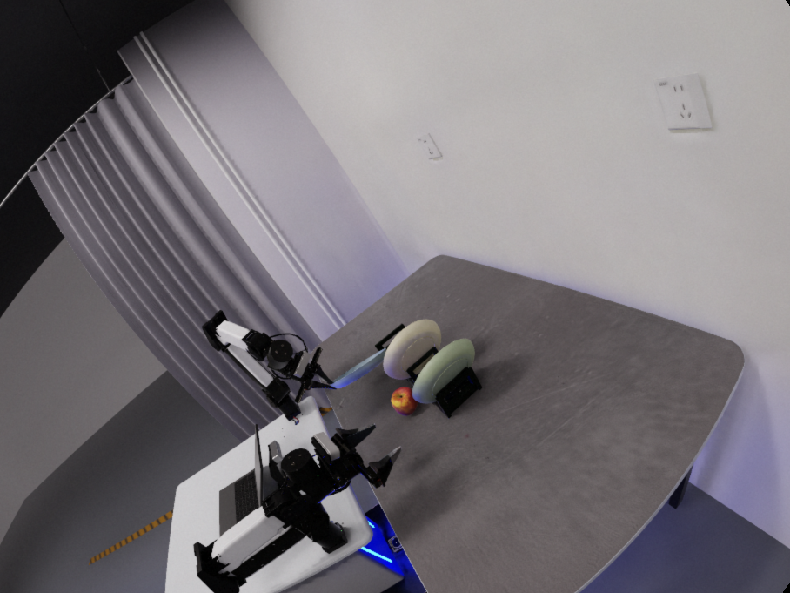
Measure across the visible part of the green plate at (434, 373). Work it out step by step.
Real size ≈ 18.7 cm
Opposite edges: (414, 399), (471, 342)
Apparent size = sqrt((471 - 414)^2 + (399 - 342)^2) = 81 px
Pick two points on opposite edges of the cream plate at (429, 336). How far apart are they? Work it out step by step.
Real size ≈ 19.1 cm
Opposite edges: (385, 373), (436, 324)
Apparent size = sqrt((436 - 385)^2 + (373 - 324)^2) = 71 px
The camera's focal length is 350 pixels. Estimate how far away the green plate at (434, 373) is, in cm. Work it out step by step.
Distance = focal length * real size / apparent size = 350 * 18.7 / 81 = 80.8 cm
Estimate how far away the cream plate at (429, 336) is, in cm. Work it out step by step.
Distance = focal length * real size / apparent size = 350 * 19.1 / 71 = 94.2 cm
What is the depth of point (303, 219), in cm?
209.1
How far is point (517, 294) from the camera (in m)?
1.05
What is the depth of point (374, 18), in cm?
81.2
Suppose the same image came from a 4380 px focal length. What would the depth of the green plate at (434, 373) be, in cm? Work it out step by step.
Distance = focal length * real size / apparent size = 4380 * 18.7 / 81 = 1011.2 cm
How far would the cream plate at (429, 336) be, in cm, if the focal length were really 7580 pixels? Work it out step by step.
Distance = focal length * real size / apparent size = 7580 * 19.1 / 71 = 2039.1 cm
